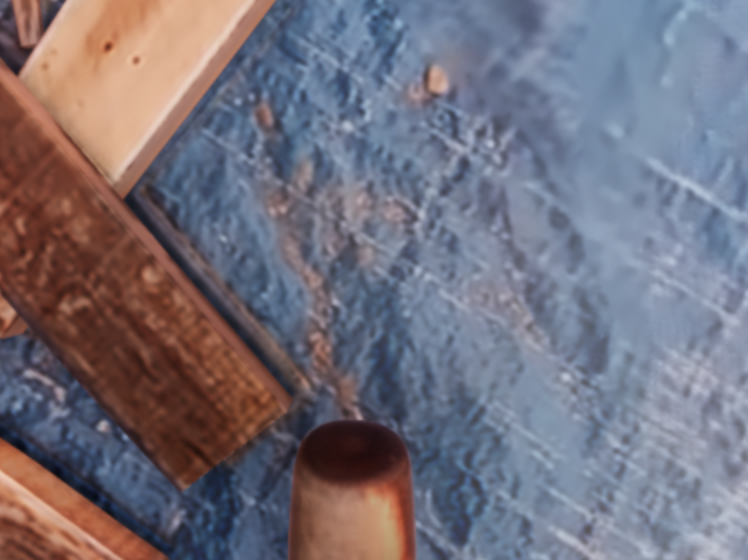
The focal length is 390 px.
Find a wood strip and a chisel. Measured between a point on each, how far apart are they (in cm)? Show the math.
Wood strip: pixel (30, 28), depth ≈ 14.7 cm
Chisel: pixel (330, 522), depth ≈ 8.7 cm
Difference in the image plane ≈ 18.6 cm
Depth difference = 14.7 - 8.7 = 6.0 cm
Straight-line distance = √(difference in the image plane² + depth difference²) = √(18.6² + 6.0²) = 19.5 cm
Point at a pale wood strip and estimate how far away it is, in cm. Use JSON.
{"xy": [111, 92], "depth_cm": 14.0}
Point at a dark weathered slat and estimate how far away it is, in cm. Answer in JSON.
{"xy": [112, 290], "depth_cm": 13.3}
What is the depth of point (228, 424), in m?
0.134
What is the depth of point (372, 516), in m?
0.087
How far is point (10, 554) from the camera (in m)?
0.147
